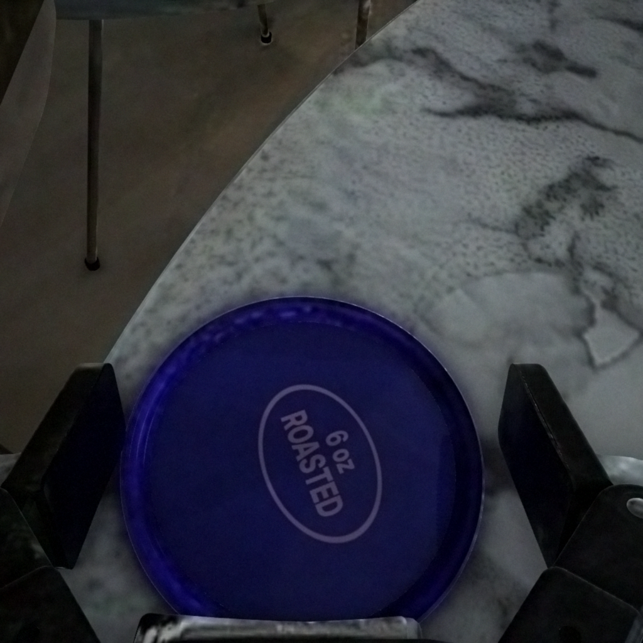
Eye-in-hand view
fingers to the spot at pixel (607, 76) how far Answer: 169 millimeters
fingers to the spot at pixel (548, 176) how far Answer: 112 millimeters
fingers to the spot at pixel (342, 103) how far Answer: 102 millimeters
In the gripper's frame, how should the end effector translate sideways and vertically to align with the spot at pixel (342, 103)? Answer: right 10 millimeters; up 43 millimeters
